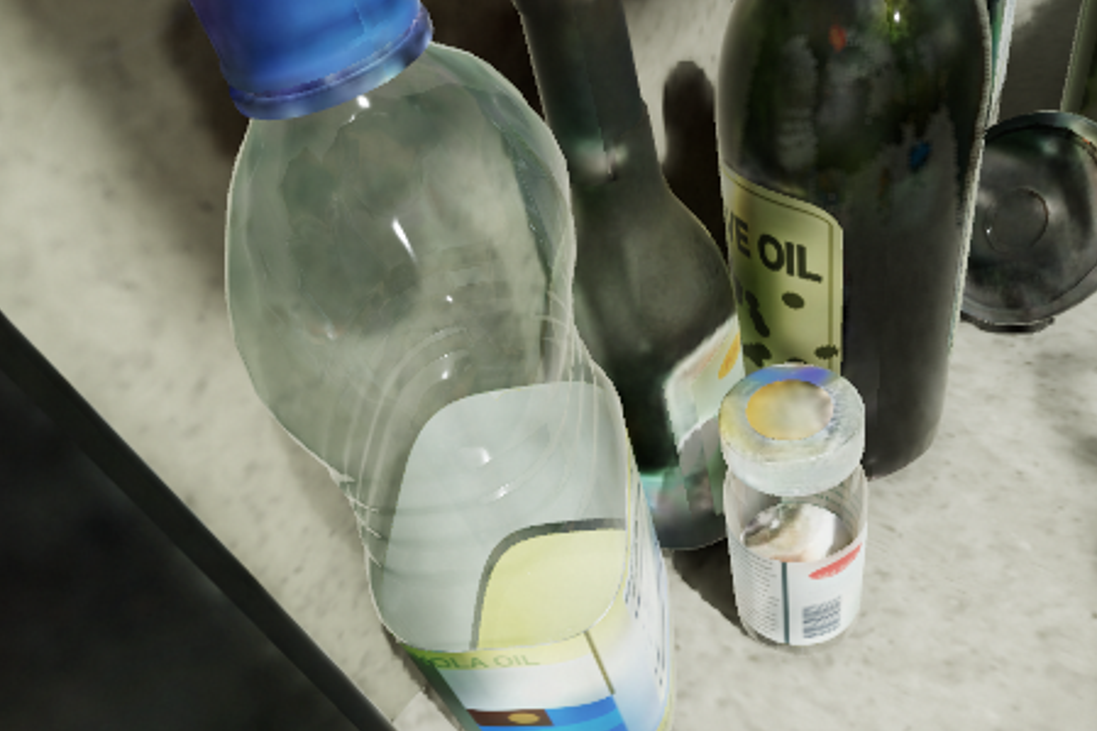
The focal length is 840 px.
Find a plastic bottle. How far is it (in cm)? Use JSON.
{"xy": [460, 460], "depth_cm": 18.5}
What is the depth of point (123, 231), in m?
0.20
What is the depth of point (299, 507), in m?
0.27
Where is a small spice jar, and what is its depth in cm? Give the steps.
Position in the image: (790, 539)
Edges: (730, 564), (864, 557)
Size in the image = sqrt((864 - 730)^2 + (564 - 557)^2) = 134 px
Physical size ≈ 4.4 cm
Depth = focal length * physical size / size in the image = 840 * 4.4 / 134 = 27.6 cm
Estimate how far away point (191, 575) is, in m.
0.09
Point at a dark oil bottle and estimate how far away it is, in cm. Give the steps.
Position in the image: (812, 169)
Edges: (721, 174), (979, 174)
Size in the image = 979 - 721 = 258 px
Physical size ≈ 8.0 cm
Depth = focal length * physical size / size in the image = 840 * 8.0 / 258 = 26.0 cm
